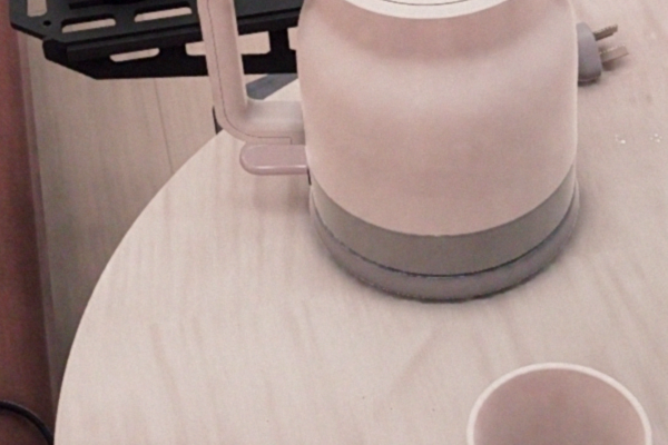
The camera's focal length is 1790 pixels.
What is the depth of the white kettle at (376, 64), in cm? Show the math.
Actual size ≈ 18.4 cm
Opposite edges: (205, 48), (576, 83)
Size in the image = √((576 - 205)² + (83 - 48)²) = 373 px
Distance = focal length × actual size / size in the image = 1790 × 18.4 / 373 = 88.3 cm
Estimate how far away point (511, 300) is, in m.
0.921
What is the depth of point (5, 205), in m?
1.464
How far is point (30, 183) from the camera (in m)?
1.519
